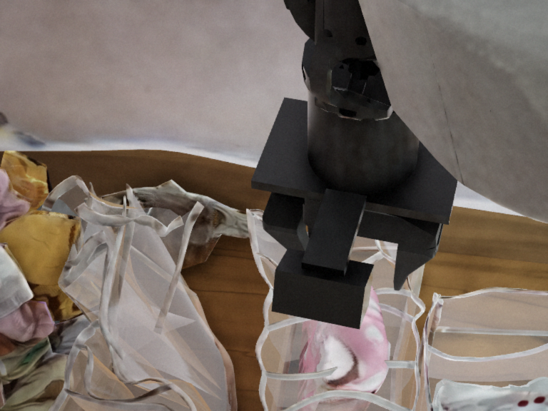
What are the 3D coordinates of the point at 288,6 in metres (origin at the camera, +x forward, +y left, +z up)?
(0.455, -0.006, 0.086)

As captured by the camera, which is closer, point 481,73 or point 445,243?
point 481,73

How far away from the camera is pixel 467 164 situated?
39.2 centimetres

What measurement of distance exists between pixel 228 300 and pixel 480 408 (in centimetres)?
22.6

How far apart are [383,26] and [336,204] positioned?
0.132m

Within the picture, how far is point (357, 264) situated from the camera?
497 mm

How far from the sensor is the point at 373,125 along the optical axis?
49.7 cm

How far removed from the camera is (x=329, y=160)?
524mm

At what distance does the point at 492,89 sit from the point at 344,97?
13.8cm

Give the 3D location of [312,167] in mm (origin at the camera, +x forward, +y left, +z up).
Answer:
(544, -20, 20)

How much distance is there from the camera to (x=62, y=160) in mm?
772

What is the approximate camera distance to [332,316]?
1.597 feet

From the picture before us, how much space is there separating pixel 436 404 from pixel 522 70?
336mm

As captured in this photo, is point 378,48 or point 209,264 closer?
point 378,48

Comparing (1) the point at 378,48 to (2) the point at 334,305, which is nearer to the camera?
(1) the point at 378,48

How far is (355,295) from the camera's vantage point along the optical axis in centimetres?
47.9

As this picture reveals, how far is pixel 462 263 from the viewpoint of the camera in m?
0.770
